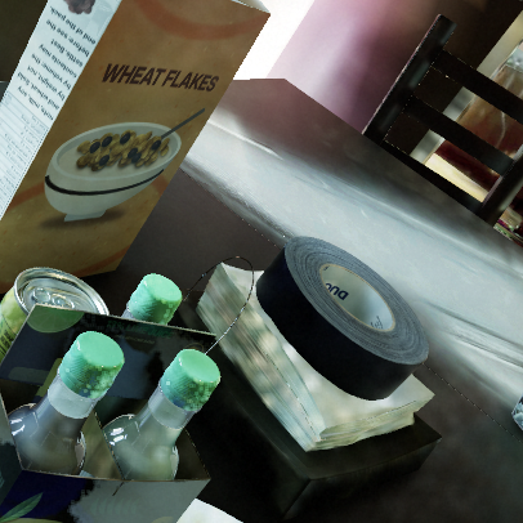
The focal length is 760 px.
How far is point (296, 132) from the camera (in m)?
1.53
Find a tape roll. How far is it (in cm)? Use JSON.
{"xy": [296, 294], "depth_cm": 62.2}
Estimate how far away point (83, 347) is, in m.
0.35
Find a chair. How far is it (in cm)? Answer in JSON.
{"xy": [385, 115], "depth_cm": 189.7}
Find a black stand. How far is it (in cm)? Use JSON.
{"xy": [256, 448], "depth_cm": 59.0}
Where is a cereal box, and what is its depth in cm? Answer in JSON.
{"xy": [155, 49], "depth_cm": 54.3}
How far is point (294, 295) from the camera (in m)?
0.62
